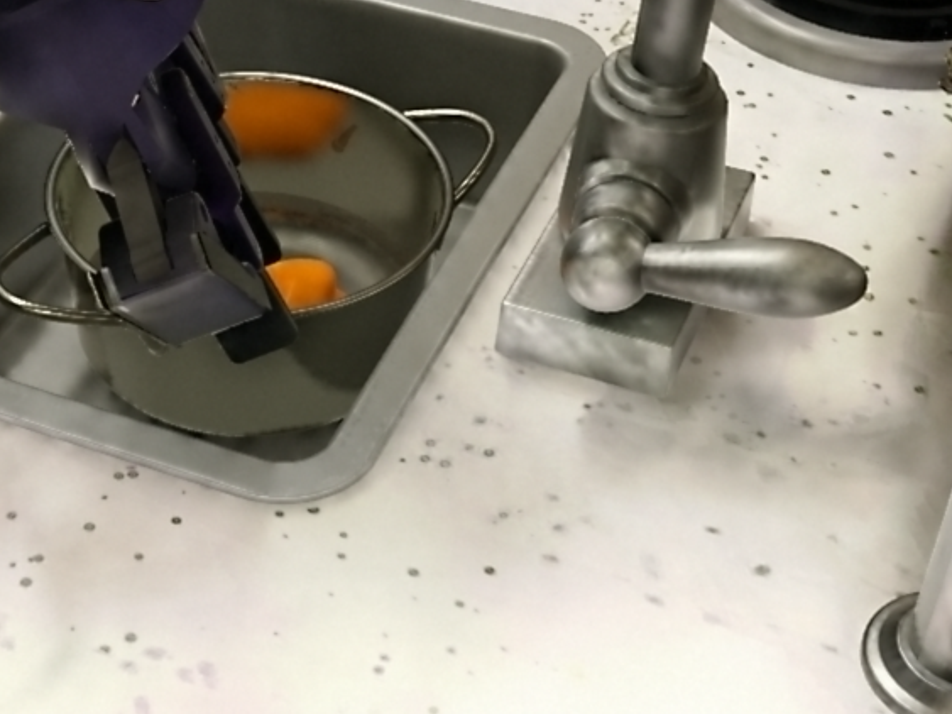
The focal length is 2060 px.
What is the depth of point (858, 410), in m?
0.567
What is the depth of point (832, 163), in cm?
65.1
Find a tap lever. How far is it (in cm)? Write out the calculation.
Position in the image: (609, 259)
Edge pixels: (565, 243), (848, 256)
Apparent size = √((848 - 565)² + (256 - 243)²) = 283 px
True size ≈ 7.2 cm
Depth = focal length × true size / apparent size = 2060 × 7.2 / 283 = 52.4 cm
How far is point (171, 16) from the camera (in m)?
0.488
